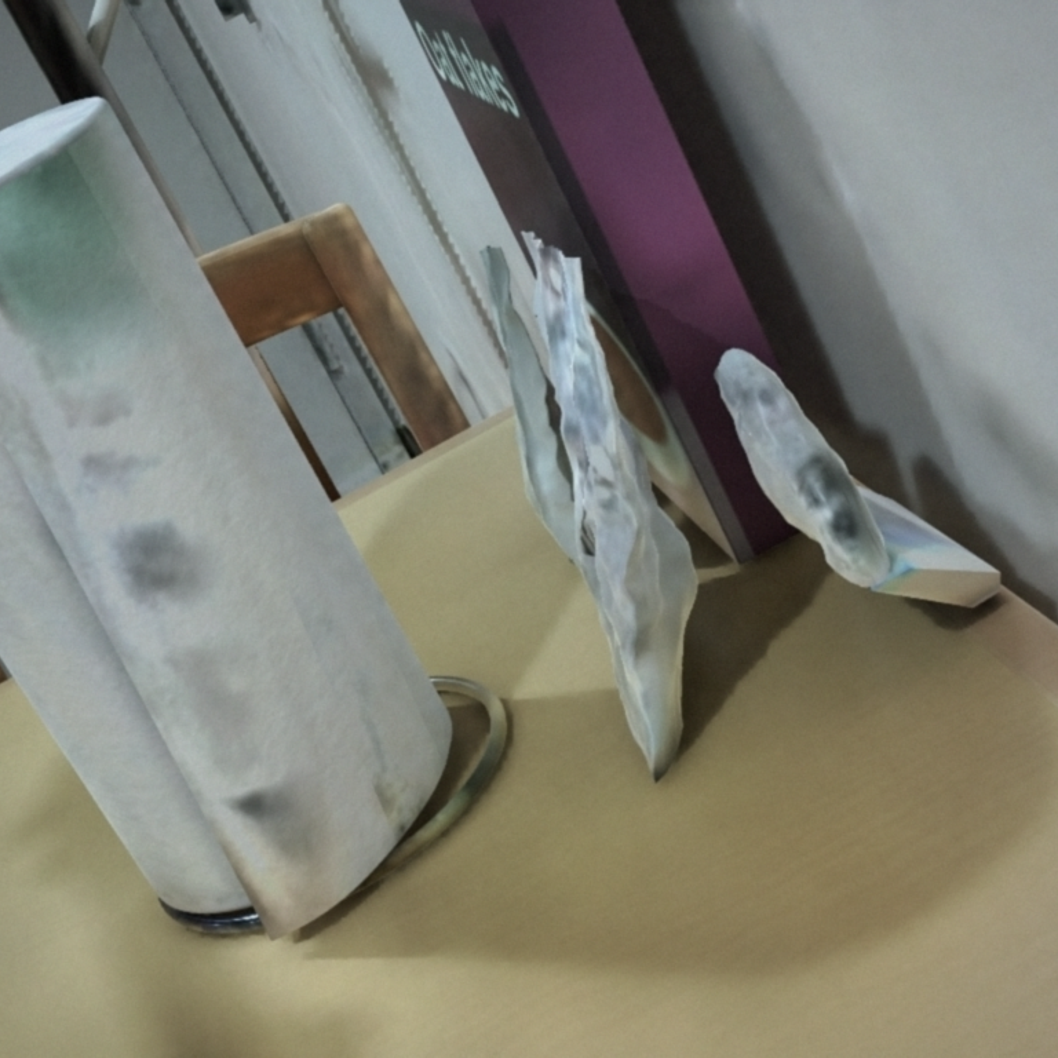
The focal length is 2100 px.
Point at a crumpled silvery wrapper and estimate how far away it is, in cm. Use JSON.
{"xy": [648, 591], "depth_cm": 74.6}
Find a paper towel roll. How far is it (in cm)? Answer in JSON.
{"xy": [288, 733], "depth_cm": 75.2}
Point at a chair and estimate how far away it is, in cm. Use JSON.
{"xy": [303, 258], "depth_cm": 132.9}
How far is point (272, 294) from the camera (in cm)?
133.5
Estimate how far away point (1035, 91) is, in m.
0.571
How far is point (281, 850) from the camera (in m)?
0.754
